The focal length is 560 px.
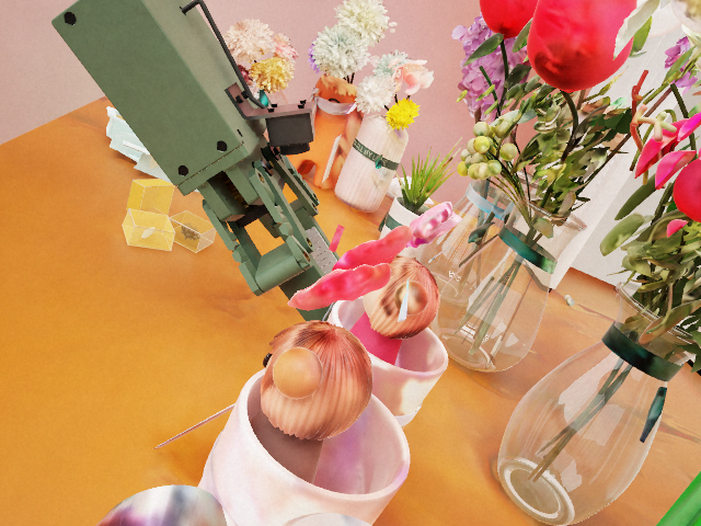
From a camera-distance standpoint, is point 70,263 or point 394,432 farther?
point 70,263

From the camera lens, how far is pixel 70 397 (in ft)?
0.85

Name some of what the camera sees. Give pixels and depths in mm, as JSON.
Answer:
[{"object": "pink ribbed vase", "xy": [370, 152], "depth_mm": 666}, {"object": "pink pot", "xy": [315, 377], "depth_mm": 167}, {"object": "white pot", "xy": [406, 205], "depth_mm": 615}]

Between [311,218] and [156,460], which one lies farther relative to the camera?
[311,218]

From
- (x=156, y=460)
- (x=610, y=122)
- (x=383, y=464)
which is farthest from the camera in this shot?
(x=610, y=122)

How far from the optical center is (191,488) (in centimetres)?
8.8

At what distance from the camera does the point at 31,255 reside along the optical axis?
0.34 meters

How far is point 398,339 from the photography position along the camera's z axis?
26.9 cm

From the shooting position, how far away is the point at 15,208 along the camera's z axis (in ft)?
1.24

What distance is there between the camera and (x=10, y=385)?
9.89 inches

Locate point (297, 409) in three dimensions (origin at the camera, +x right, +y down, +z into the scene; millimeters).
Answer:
(-17, 46, 174)

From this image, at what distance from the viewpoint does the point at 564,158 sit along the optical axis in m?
0.37

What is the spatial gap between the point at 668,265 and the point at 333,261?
190 mm

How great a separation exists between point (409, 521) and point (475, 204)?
0.32 metres

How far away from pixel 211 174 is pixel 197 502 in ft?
0.67

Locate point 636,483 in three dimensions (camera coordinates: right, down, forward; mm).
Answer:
(209, 161, 406)

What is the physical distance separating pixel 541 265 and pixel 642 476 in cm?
17.6

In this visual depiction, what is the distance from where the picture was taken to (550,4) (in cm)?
29.9
